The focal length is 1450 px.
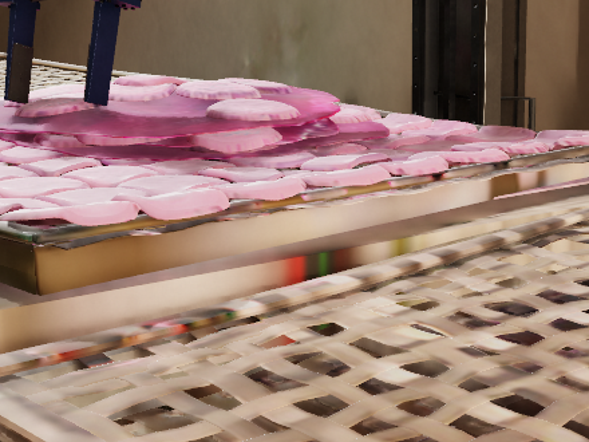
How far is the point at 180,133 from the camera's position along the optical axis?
3.882 ft

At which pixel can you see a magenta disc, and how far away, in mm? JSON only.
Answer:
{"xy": [138, 115], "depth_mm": 1255}

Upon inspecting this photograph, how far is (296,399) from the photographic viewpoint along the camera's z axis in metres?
0.749

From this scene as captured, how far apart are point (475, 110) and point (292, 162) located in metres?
0.902

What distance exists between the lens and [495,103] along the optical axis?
6.656 ft

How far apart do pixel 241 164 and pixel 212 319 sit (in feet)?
1.042

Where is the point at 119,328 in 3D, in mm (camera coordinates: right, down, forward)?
(-102, 63, 841)

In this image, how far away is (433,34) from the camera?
2.098m

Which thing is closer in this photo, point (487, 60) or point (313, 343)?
point (313, 343)

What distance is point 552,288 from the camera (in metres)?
0.938

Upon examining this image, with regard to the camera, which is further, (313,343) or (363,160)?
(363,160)

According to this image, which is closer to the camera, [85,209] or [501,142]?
[85,209]

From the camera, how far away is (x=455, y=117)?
2101 mm

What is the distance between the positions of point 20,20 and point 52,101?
83mm

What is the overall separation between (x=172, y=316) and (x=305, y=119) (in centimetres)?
41.8

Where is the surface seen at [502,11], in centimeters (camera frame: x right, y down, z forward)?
(29.3, -29.5, 205.0)

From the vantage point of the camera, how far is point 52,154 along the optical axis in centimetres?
119.6

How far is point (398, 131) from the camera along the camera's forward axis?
1.348m
